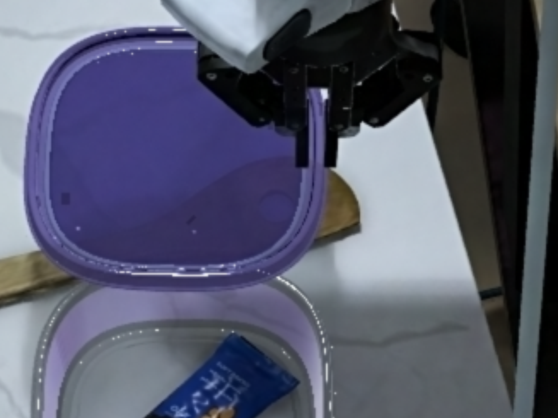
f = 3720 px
Which one is more in the foreground, point <483, 301> or the blue packet @ <229, 376>?
blue packet @ <229, 376>
Find the distance between the wooden spatula @ <4, 275> and the camera. Report lengths in m.
2.11
depth of point <325, 311>
Report lengths in m.
2.10
Measure the wooden spatula @ <4, 275> to point <261, 106>, straight line. Report lengths in m.
0.22
How much distance separates the camera from point <447, 241>? Report lengths in m.
2.12
I need the actual distance from point <325, 311> to the blue packet @ <229, 376>, not the on-screen one. Report lengths in m.
0.08
Guess how far point <449, 222> is from the lens. Report lengths in m.
2.13
